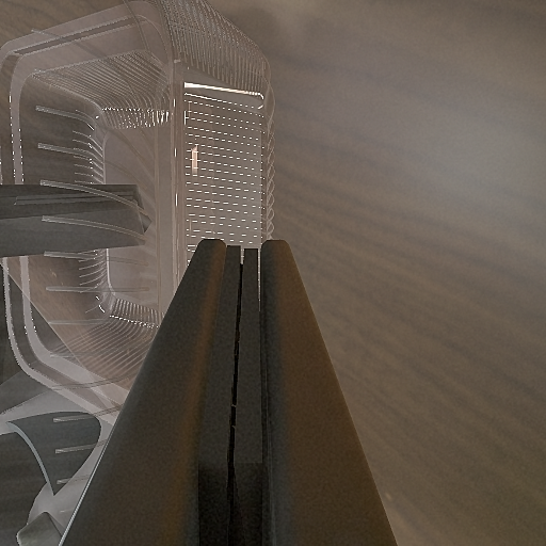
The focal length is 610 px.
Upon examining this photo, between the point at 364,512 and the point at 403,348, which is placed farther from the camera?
the point at 403,348

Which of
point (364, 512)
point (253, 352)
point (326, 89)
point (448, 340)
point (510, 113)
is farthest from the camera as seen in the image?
point (326, 89)

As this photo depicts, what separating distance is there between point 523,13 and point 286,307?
126 millimetres

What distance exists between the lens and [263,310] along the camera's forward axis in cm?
6.7

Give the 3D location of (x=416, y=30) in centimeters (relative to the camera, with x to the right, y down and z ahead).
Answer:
(4.0, -6.8, 17.3)

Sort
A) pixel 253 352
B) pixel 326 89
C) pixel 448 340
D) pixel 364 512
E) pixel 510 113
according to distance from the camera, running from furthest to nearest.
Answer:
pixel 326 89
pixel 448 340
pixel 510 113
pixel 253 352
pixel 364 512

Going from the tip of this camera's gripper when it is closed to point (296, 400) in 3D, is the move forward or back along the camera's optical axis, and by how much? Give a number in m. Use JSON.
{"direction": "back", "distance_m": 0.045}

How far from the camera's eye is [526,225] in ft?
0.515

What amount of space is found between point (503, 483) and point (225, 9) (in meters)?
0.186

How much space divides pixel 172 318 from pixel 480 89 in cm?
13.0

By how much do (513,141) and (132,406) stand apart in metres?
0.139

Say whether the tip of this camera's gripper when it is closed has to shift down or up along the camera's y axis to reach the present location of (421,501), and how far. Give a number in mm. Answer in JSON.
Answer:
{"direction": "down", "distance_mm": 64}

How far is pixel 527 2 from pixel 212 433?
147 mm

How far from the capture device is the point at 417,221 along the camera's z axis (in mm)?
180

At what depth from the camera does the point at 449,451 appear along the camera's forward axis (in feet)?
0.594

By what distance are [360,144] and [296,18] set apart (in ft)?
0.164

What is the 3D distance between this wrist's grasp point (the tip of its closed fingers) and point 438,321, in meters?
0.101

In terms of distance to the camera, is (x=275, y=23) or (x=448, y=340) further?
(x=275, y=23)

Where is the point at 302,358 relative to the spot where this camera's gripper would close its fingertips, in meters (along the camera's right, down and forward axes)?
(0.007, 0.000, -0.038)

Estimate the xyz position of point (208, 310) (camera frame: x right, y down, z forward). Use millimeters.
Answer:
(-7, 4, 64)

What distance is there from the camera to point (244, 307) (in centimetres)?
6.7

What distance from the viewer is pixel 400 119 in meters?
0.180

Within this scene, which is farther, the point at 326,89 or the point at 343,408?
the point at 326,89

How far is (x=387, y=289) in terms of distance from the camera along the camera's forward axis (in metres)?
0.190

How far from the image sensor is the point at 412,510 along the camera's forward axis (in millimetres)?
193

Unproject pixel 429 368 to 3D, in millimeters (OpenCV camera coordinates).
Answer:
(47, 28, 183)

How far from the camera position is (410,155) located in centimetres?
17.9
